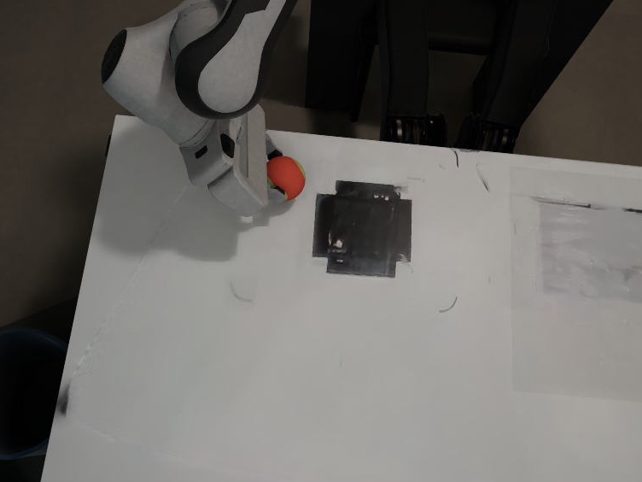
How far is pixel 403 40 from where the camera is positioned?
4.328ft

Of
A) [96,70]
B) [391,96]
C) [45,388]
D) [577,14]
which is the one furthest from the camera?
[96,70]

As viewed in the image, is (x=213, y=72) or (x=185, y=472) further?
(x=185, y=472)

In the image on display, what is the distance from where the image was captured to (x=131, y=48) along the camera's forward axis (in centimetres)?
73.3

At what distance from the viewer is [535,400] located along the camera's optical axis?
2.971 ft

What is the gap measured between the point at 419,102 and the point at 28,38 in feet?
4.204

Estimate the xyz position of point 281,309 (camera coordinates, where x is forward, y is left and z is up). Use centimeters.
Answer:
(92.6, 5.7, -10.0)

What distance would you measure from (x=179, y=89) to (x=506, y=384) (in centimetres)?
59.7

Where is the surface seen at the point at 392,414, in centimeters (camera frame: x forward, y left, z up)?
(88.9, -9.9, -24.0)

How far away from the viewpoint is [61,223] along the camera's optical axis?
5.691 ft

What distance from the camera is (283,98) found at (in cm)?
189.1

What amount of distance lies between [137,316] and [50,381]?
83.1 cm

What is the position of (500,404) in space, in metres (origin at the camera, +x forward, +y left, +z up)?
(0.901, -0.253, -0.230)

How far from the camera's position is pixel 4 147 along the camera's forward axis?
1.794 metres

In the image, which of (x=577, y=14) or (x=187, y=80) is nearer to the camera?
(x=187, y=80)

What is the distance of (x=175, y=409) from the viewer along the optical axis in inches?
34.44

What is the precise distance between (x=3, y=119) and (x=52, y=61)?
0.225 meters

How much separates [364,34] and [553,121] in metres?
0.757

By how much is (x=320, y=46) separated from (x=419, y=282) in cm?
85.6

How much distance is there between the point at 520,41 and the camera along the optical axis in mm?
1331

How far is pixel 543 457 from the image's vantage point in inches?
34.72

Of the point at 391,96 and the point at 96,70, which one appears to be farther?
the point at 96,70

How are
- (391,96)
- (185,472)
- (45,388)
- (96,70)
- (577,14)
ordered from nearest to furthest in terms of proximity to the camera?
(185,472), (391,96), (577,14), (45,388), (96,70)
